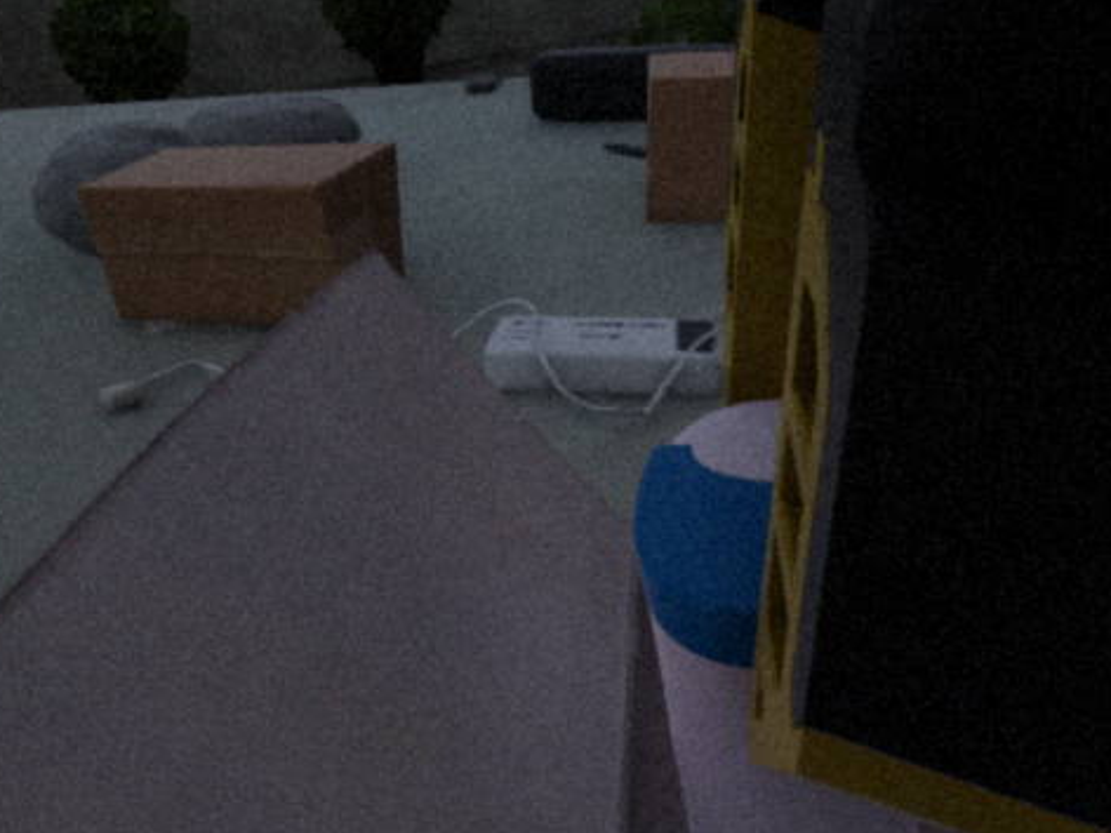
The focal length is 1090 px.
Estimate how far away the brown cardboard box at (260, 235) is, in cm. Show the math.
Physical span ~ 24.8 cm
Opposite edges: (94, 240), (402, 231)
Span in pixels = sqrt((402 - 94)**2 + (240 - 231)**2) = 308 px
Depth = focal length * physical span / span in pixels = 1090 * 24.8 / 308 = 87.8 cm
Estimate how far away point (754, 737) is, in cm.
10.2
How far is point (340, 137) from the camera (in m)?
1.344
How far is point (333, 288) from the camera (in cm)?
16.9
